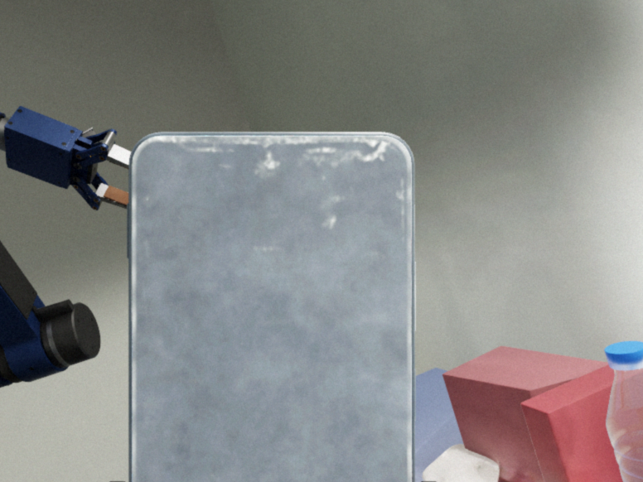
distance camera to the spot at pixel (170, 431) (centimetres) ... 14.3
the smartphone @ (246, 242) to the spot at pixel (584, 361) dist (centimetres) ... 59.1
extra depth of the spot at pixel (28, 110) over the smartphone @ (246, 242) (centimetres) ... 51.1
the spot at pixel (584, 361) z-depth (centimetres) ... 62.8
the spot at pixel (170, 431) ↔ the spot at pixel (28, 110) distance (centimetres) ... 64.2
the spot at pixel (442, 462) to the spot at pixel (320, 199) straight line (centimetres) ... 63.6
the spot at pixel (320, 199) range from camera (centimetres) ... 14.4
